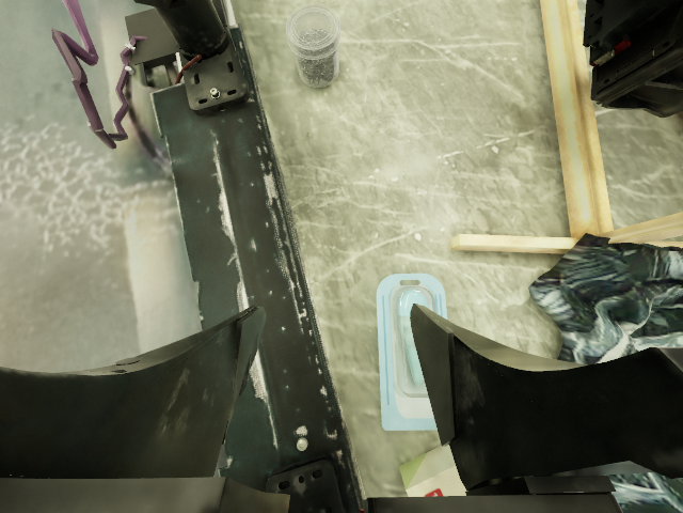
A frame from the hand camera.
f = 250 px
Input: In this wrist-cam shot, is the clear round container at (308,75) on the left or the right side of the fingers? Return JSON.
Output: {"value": "left"}
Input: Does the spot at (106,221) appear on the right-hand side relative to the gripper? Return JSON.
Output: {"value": false}
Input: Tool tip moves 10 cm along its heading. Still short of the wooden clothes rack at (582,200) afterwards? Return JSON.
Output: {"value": true}
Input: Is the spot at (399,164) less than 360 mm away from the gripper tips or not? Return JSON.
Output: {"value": true}
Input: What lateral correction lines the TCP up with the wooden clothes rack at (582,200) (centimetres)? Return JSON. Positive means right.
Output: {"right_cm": 24.2}
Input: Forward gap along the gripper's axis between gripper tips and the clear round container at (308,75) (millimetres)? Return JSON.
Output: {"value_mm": 287}
